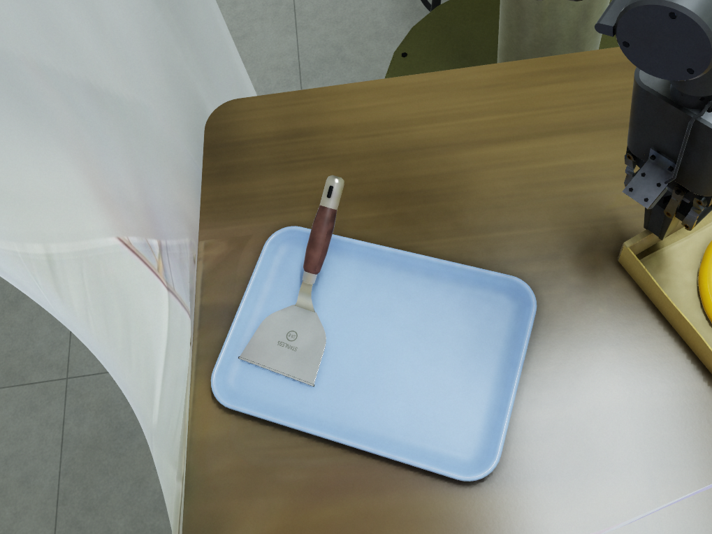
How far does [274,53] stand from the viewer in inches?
76.34

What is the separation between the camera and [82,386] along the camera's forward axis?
1.61 m

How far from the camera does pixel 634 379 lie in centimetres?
71.2

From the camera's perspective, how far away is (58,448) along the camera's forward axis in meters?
1.56

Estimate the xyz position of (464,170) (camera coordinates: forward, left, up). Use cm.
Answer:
(84.2, -12.9, 11.4)

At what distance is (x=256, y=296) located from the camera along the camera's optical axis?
806mm

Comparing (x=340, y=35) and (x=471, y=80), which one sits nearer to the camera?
(x=471, y=80)

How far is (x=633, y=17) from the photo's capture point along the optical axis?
399 mm

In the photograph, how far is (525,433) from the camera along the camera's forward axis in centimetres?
70.7

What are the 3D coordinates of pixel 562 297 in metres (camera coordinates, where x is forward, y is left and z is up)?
(0.759, -0.222, -0.033)

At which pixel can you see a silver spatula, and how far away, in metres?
[292,353], 0.773 metres

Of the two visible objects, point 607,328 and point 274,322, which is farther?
point 274,322

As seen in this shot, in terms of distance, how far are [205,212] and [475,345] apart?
1.207 ft

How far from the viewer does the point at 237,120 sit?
3.032ft

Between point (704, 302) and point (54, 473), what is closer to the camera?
point (704, 302)

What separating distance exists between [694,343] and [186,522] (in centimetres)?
54.0

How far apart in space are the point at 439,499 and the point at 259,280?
0.31 metres

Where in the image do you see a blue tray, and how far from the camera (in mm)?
(439, 402), 730 mm

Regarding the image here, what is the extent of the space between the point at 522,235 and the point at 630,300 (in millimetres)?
134
